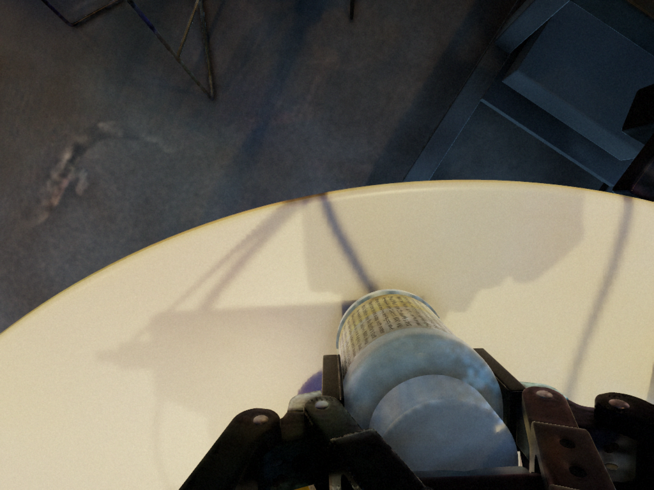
Prompt: Compare the depth of the spot at pixel (x=156, y=318) and the spot at pixel (x=410, y=327); which is closer to the camera?
Response: the spot at pixel (x=410, y=327)

Prompt: What's the depth to the spot at pixel (x=105, y=373)? No need to be exact.
Response: 21 centimeters

Prompt: Check which of the spot at pixel (x=226, y=71) and the spot at pixel (x=138, y=268) is farther from the camera.
Response: the spot at pixel (x=226, y=71)

